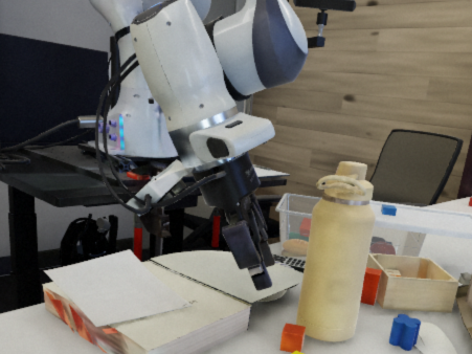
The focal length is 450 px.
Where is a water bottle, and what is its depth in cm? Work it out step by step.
Pixel: (343, 269)
Edge pixels: (321, 340), (346, 200)
Size in pixels = √((346 − 321)² + (340 − 200)²) = 142 px
Physical size ≈ 20.9 cm
Depth = focal length × physical size / size in pixels = 450 × 20.9 / 142 = 66.2 cm
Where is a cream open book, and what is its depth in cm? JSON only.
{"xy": [187, 333], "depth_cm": 57.7}
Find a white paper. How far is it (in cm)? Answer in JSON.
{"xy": [118, 289], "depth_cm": 67.1}
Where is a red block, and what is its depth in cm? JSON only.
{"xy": [293, 345], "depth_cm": 63.3}
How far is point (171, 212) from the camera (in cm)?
102.8
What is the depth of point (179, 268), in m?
0.779
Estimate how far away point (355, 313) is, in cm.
67.7
